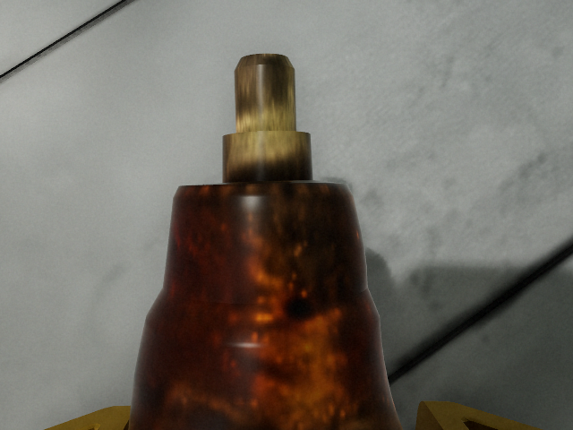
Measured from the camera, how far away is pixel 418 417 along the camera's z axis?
0.09m

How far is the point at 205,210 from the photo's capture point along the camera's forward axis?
0.210 ft

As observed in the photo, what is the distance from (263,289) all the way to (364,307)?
0.01 meters

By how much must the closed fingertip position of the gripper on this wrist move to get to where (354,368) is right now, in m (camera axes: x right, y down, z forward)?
(0.009, -0.017, -0.029)

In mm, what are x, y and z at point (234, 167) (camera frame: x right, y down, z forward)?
(-7, -6, 70)

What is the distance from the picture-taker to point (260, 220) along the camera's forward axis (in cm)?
6.2

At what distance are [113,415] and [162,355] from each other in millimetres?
25

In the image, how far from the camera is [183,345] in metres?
0.06

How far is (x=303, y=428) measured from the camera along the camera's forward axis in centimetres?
5.9

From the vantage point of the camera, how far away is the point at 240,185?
63mm

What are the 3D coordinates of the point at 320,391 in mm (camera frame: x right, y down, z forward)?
(4, 19, 60)

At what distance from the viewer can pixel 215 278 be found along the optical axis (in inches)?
2.47

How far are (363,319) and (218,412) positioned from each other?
0.77 inches

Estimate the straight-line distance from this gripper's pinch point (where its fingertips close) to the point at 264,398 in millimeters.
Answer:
36

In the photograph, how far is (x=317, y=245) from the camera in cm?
6.3

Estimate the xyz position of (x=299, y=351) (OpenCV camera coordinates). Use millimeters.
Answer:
(1, 15, 60)

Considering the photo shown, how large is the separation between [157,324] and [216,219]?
15 millimetres

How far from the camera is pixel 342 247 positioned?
0.07m

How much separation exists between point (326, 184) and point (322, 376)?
0.02 meters
